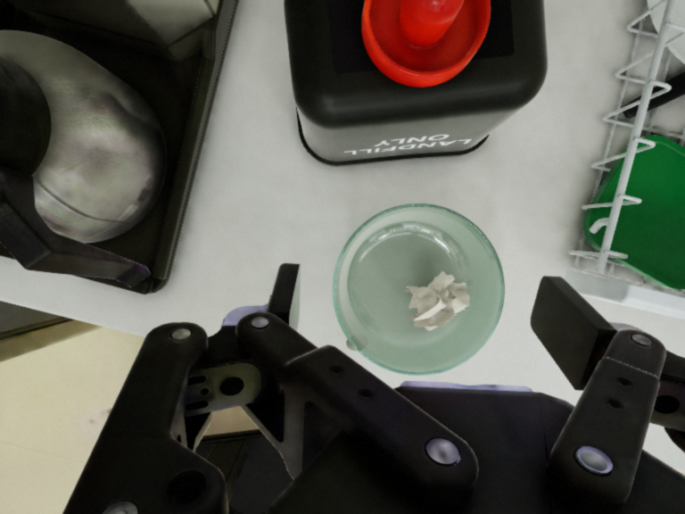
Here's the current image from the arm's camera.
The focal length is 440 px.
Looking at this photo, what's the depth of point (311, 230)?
17.5 inches.
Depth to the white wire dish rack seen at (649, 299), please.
12.4 inches.
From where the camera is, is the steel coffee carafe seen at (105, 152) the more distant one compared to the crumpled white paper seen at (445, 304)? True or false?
False.
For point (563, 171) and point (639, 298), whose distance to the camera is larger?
Point (563, 171).
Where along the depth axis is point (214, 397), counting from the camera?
4.3 inches.
